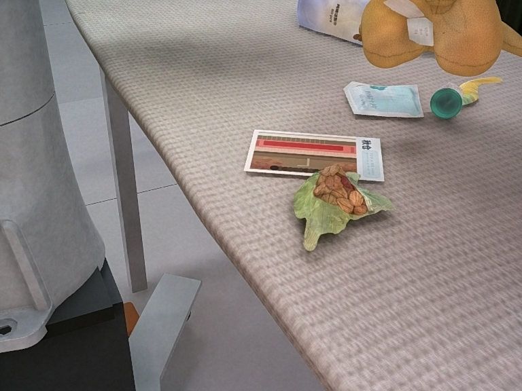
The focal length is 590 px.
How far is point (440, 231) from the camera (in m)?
0.51
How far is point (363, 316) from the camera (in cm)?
42.3
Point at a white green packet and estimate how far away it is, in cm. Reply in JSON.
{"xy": [389, 100], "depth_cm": 71.3}
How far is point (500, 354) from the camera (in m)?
0.40
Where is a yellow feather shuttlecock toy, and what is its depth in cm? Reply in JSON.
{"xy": [448, 108], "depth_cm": 69.2}
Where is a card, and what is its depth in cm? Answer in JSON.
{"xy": [274, 155], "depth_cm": 61.0}
